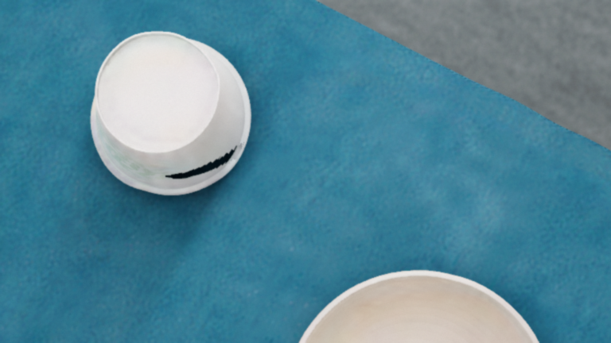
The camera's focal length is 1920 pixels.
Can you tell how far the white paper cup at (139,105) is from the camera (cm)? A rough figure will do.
83 centimetres
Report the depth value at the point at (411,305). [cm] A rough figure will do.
88 centimetres
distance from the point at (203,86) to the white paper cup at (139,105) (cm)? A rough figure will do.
3 centimetres
